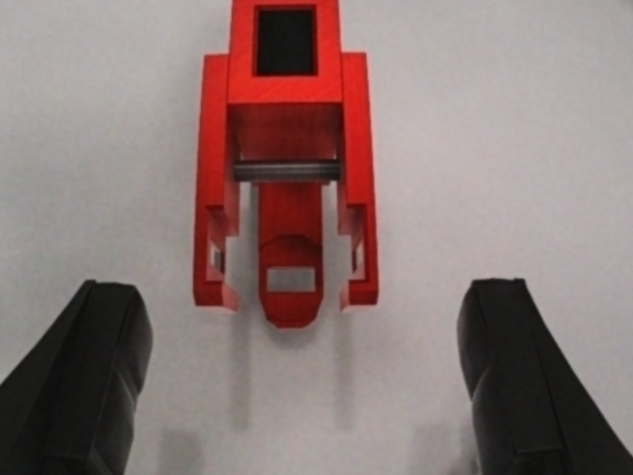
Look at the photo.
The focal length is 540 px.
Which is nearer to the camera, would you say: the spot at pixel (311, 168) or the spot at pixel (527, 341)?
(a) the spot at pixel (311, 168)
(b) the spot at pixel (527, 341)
(b)
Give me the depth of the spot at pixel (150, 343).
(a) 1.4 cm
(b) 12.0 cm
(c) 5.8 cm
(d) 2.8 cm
(b)
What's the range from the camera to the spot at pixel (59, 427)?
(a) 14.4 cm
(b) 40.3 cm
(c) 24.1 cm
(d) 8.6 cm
(d)
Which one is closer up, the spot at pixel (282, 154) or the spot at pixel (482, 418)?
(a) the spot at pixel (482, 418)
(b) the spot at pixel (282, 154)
(a)
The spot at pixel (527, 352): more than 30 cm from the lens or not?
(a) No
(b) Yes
(a)
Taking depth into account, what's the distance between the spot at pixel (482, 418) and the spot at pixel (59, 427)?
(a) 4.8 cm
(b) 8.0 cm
(b)
